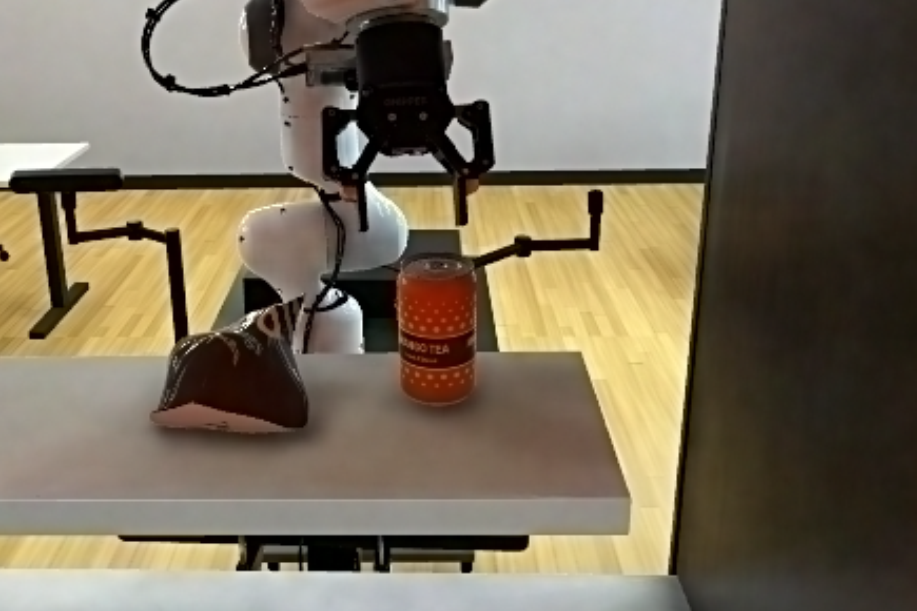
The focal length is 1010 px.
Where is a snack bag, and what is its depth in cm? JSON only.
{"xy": [230, 369], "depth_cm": 72.5}
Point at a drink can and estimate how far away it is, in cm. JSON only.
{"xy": [433, 371], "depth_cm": 73.0}
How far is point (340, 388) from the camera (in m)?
0.776
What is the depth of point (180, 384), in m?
0.732
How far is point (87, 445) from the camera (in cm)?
71.2
